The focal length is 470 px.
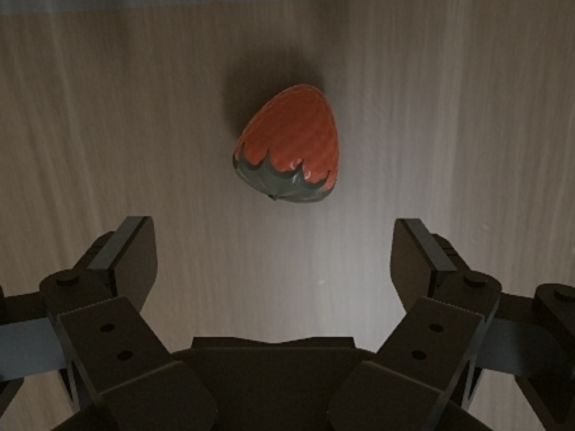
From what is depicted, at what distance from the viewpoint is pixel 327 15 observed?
0.654 ft

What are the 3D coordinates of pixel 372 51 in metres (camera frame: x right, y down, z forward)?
(0.037, -0.071, 0.205)

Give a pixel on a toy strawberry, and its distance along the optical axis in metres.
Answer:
(303,172), 0.179 metres

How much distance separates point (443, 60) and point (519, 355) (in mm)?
143

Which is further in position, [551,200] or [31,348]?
[551,200]

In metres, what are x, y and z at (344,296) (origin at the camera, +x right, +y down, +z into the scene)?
(0.030, 0.043, 0.250)

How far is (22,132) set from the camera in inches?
8.45

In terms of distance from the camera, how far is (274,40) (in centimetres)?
20.2

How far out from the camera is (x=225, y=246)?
23.8cm

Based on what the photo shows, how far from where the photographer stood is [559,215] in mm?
236

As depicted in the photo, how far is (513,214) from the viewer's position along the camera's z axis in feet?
0.771

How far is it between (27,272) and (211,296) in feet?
0.306

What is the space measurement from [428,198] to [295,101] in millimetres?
87

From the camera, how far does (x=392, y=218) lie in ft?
0.768

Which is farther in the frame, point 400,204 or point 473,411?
point 473,411

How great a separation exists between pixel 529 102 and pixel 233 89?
0.441 feet

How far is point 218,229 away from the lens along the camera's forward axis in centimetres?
23.4

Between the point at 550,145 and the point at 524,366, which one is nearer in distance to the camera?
the point at 524,366
